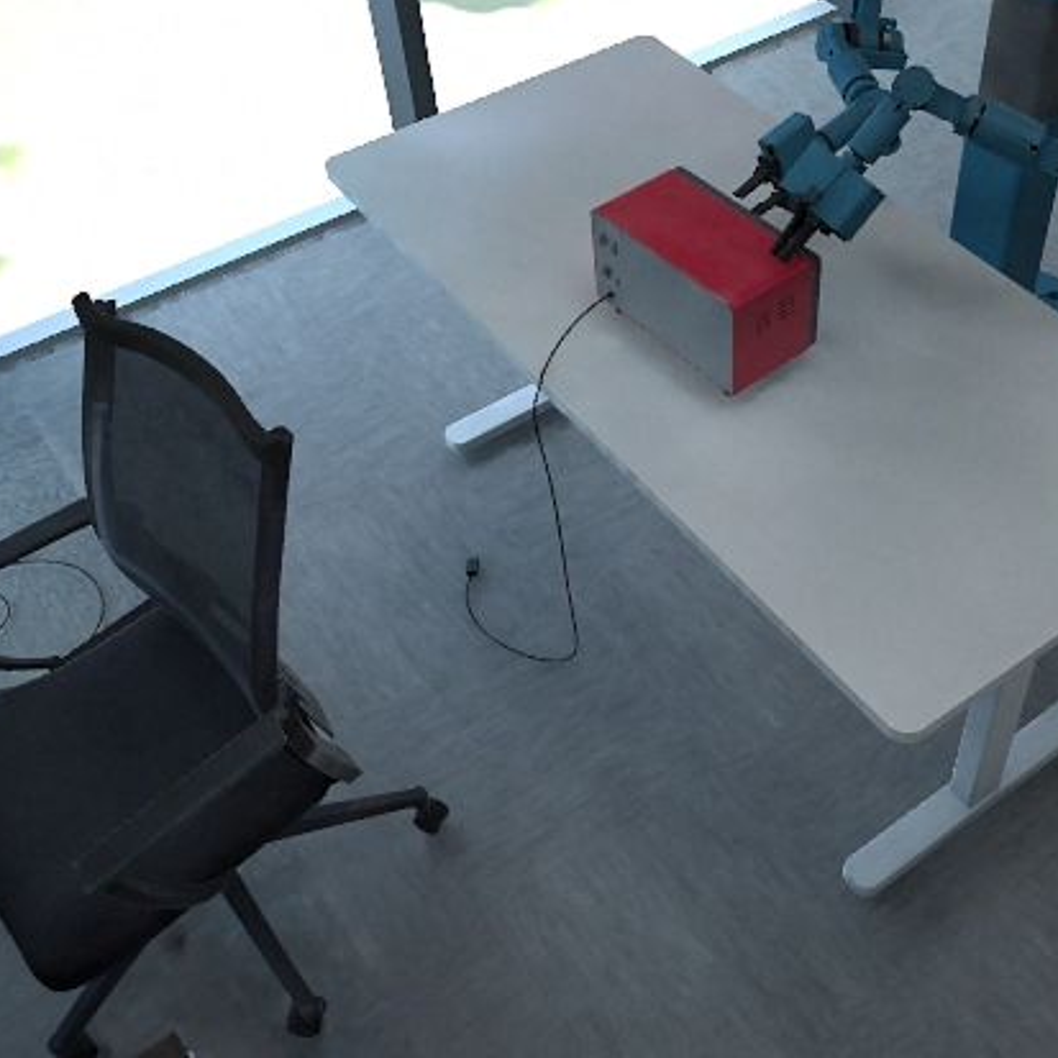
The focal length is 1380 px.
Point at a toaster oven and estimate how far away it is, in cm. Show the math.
Pixel: (664, 267)
Opposite edges: (607, 200), (805, 350)
Apparent size = √((805 − 607)² + (350 − 200)²) = 248 px
Physical size ≈ 38.8 cm
Distance from the camera = focal length × physical size ÷ apparent size = 1380 × 38.8 ÷ 248 = 215.9 cm
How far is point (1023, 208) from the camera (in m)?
2.54
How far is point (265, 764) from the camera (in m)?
1.99
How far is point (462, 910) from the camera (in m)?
2.36
